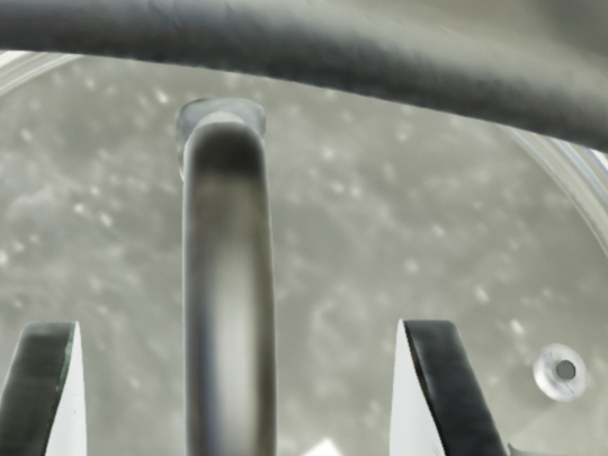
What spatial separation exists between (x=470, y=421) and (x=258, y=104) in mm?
103

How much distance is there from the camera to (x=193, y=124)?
21.3 cm

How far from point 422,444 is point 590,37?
0.046 m

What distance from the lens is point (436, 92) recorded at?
0.121 meters

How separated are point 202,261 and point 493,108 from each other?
49 mm

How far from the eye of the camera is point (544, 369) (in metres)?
0.206

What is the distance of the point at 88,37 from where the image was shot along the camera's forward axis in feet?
0.383

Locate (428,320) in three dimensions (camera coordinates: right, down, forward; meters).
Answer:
(0.015, 0.011, 0.148)

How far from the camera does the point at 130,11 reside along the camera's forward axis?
0.114 m

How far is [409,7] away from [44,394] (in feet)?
0.181

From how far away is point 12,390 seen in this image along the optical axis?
0.421 ft

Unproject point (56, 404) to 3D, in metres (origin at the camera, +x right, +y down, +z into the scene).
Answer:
(-0.026, 0.019, 0.126)

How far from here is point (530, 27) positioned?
0.121 meters

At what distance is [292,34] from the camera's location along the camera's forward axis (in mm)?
116

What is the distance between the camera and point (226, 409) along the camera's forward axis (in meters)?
0.152

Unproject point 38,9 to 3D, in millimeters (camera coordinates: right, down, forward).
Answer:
(-25, -21, 114)
